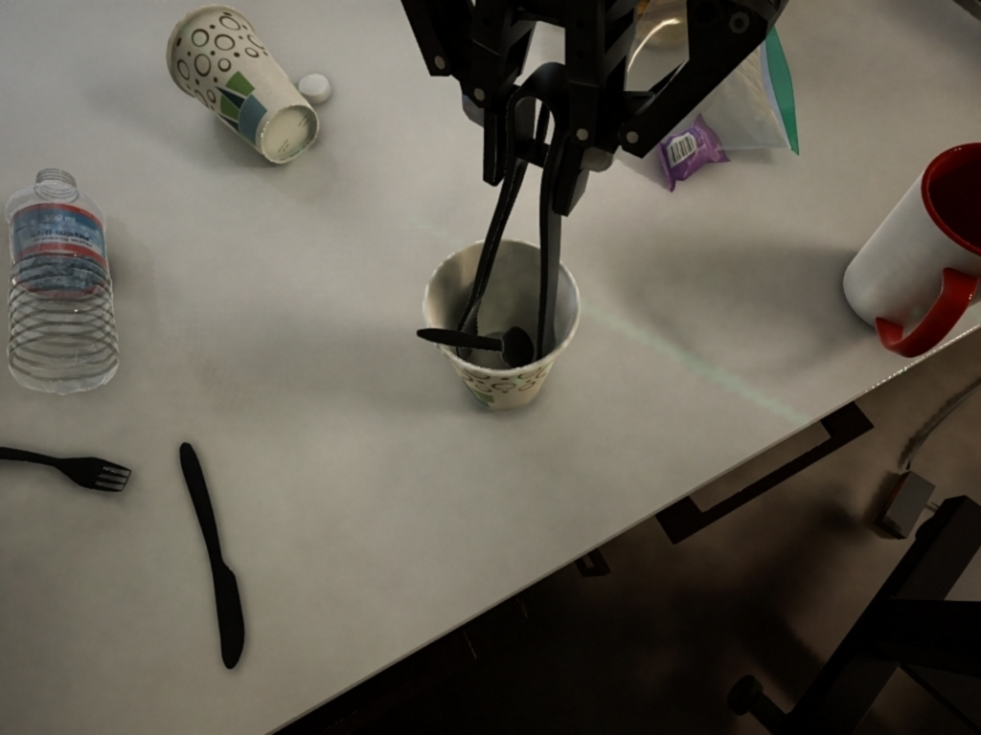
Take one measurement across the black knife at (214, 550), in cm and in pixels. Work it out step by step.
Real size ≈ 15.2 cm
Opposite edges: (192, 446), (238, 662)
Apparent size = sqrt((238 - 192)^2 + (662 - 446)^2) = 221 px
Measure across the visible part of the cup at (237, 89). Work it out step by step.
Real size ≈ 7.1 cm
Opposite edges: (214, 113), (272, 56)
Apparent size = sqrt((272 - 214)^2 + (113 - 56)^2) = 81 px
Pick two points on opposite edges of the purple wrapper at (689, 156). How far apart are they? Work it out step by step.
Real size ≈ 3.5 cm
Opposite edges: (678, 134), (697, 170)
Apparent size = sqrt((697 - 678)^2 + (170 - 134)^2) = 41 px
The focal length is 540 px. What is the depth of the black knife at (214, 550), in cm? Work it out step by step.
Depth = focal length * real size / apparent size = 540 * 15.2 / 221 = 37.1 cm
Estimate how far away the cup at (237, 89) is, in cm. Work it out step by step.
Depth = focal length * real size / apparent size = 540 * 7.1 / 81 = 47.3 cm
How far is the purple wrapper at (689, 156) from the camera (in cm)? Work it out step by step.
Depth = focal length * real size / apparent size = 540 * 3.5 / 41 = 46.1 cm
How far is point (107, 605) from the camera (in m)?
0.36
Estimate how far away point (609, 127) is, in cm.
19.6
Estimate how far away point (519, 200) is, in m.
0.47
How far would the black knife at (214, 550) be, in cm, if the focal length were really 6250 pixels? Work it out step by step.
Depth = focal length * real size / apparent size = 6250 * 15.2 / 221 = 429.9 cm
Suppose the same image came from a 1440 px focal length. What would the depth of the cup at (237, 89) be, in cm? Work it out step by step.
Depth = focal length * real size / apparent size = 1440 * 7.1 / 81 = 126.2 cm
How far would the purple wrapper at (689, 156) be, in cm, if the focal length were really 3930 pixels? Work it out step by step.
Depth = focal length * real size / apparent size = 3930 * 3.5 / 41 = 335.5 cm
